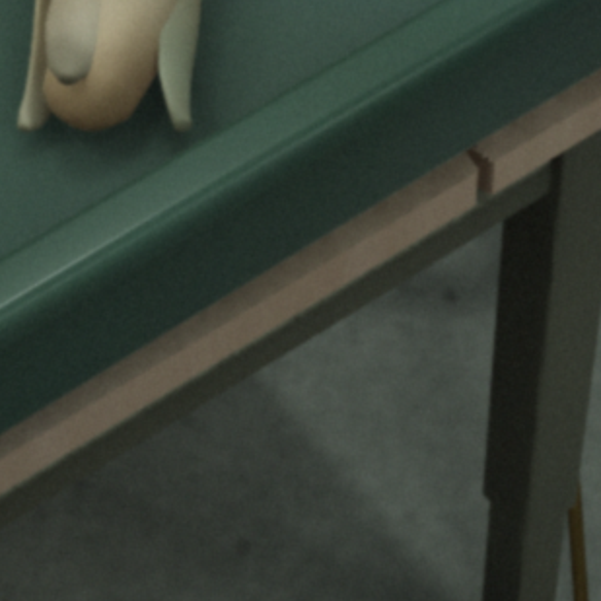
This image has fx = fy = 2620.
As seen in the photo, which lies farther from the camera: the point at <526, 331> or the point at <265, 212>? the point at <526, 331>
As seen in the photo, which lies farther from the camera: the point at <312, 55> or the point at <125, 253>? the point at <312, 55>
As seen in the photo, which lies farther from the camera: the point at <129, 57> or the point at <59, 298>? the point at <129, 57>
Estimate the distance between the camera and the point at <0, 405>. Roughly is fine. 0.55 meters
I want to know how far the point at <526, 331> is from the point at <265, 212>. Roughly is fine. 0.28 meters
